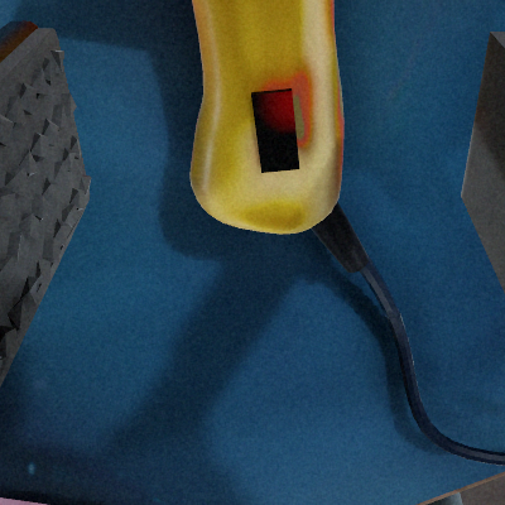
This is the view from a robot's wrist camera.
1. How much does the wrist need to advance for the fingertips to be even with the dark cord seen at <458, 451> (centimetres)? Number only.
3.2
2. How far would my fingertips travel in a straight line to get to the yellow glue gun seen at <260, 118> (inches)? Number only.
0.9
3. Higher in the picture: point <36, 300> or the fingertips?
the fingertips
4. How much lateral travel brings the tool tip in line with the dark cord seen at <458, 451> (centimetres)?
right by 5.0
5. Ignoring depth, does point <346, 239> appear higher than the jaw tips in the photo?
no
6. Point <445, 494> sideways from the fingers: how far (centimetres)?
right by 5.4
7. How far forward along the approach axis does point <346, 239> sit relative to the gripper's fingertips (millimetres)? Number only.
30
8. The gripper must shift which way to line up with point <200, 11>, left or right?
left
